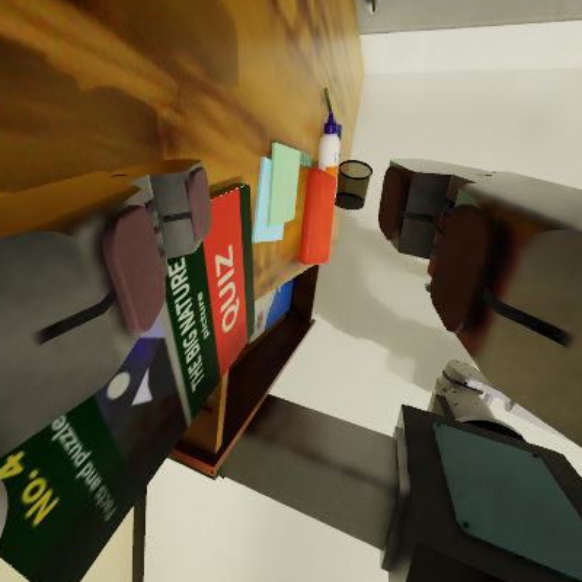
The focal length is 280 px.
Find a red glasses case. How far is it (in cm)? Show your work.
Position in the image: (320, 243)
Opposite edges: (313, 264), (322, 170)
Size in the image = √((322 − 313)² + (264 − 170)²) = 94 px
Actual size ≈ 16.3 cm
Depth = focal length × actual size ÷ size in the image = 280 × 16.3 ÷ 94 = 48.6 cm
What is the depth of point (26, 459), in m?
0.119
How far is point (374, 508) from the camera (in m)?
0.437
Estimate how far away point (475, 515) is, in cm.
37.6
